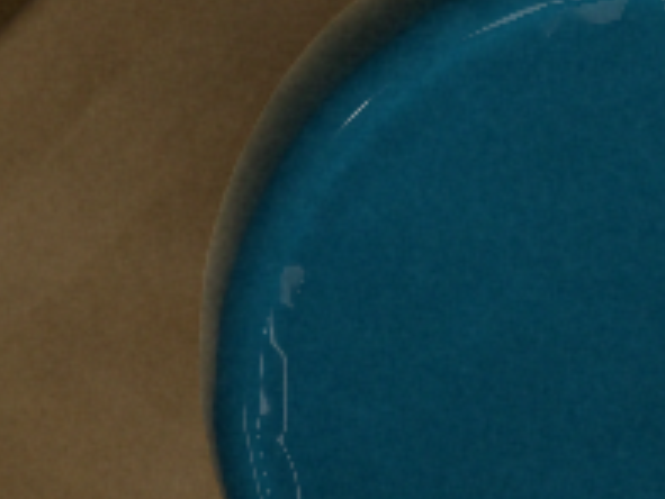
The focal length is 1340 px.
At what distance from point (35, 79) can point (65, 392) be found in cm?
5.6

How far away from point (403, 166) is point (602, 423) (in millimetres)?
17

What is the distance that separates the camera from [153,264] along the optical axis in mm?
248

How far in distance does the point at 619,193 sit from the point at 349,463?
2.0 centimetres

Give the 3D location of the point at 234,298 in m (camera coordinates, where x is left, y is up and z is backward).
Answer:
(0.005, -0.003, -0.070)

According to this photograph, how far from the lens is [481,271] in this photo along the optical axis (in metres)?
0.069

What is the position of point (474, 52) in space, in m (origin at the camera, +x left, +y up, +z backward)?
(-0.007, 0.010, -0.067)

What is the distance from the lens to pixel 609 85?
0.067 meters

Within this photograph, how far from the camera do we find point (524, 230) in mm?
69

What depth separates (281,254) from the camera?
6.9cm

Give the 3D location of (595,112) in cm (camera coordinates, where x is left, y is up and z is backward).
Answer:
(-1.3, 0.7, -6.7)

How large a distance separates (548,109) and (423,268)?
10 millimetres

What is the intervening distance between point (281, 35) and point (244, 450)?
176 millimetres

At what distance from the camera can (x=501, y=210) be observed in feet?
0.225

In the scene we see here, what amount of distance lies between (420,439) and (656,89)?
0.022 m

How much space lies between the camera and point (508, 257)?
6.9cm

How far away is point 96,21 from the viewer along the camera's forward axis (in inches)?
9.60

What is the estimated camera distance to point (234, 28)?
24.1 cm
